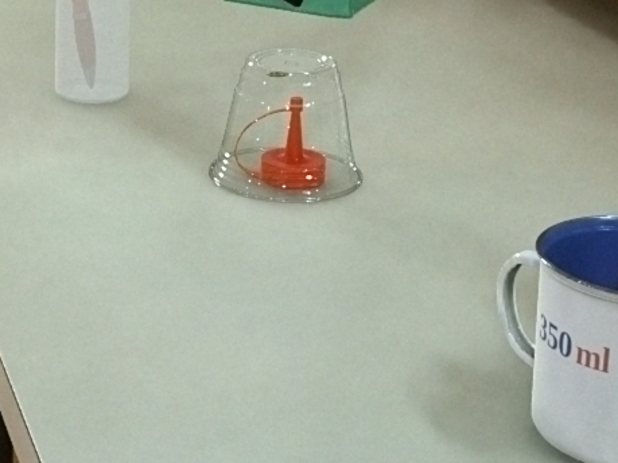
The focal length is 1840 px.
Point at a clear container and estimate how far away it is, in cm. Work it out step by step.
Position in the image: (268, 159)
Edges: (226, 125), (348, 125)
Span in pixels = 348 - 226 = 122 px
Actual span ≈ 7.5 cm
Depth = focal length * actual span / span in pixels = 1840 * 7.5 / 122 = 113.1 cm
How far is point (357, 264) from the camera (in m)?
1.02
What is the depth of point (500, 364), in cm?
90.8
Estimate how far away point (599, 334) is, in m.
0.79
